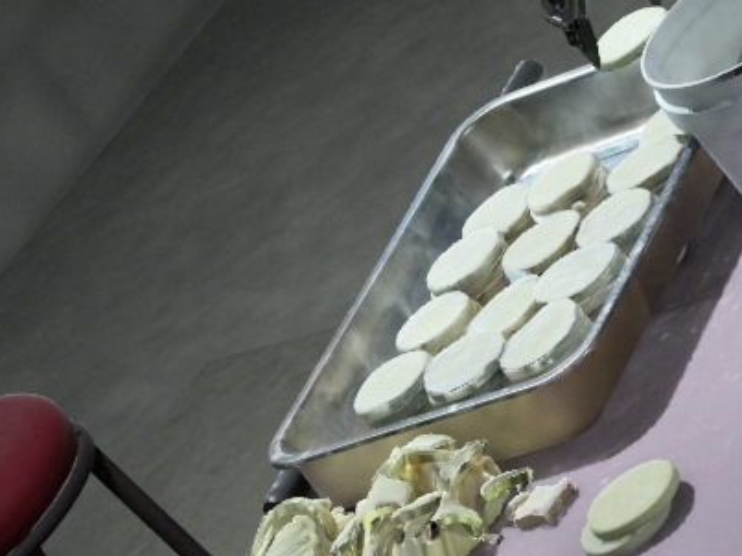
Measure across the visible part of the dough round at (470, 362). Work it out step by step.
Physical size ≈ 7.3 cm
Edge pixels: (427, 391), (506, 339)
Size in pixels = √((506 − 427)² + (391 − 339)²) = 95 px
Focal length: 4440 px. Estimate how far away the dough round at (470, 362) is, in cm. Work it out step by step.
Distance from the camera = focal length × physical size / size in pixels = 4440 × 7.3 / 95 = 341.2 cm
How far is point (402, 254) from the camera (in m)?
3.662
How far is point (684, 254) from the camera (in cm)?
347.7
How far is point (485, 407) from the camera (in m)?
3.329
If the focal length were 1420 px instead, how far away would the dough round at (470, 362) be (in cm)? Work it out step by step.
Distance from the camera = focal length × physical size / size in pixels = 1420 × 7.3 / 95 = 109.1 cm
